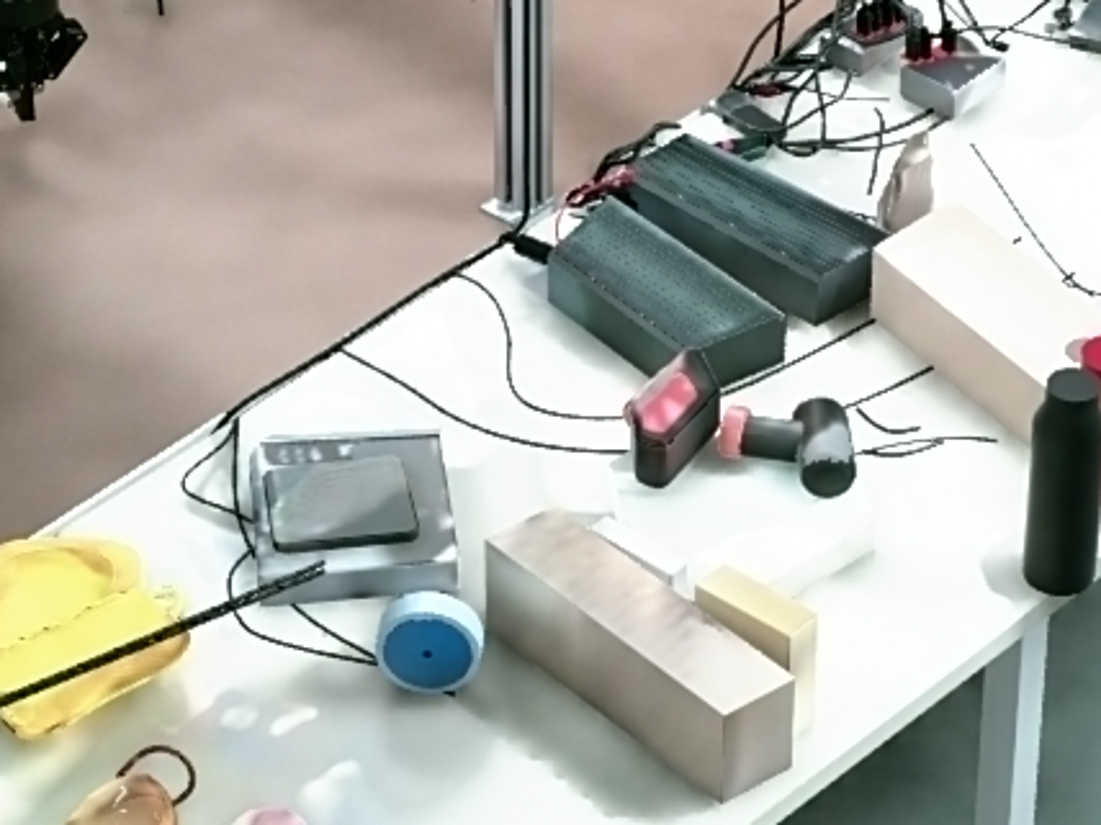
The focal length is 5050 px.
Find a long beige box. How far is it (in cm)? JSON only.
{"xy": [945, 276], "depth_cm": 465.7}
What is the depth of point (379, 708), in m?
4.28
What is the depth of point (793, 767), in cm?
422.7
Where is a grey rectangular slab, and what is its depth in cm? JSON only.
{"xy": [330, 505], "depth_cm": 442.2}
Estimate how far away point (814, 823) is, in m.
5.22
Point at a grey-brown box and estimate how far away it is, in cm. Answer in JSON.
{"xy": [613, 636], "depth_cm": 421.1}
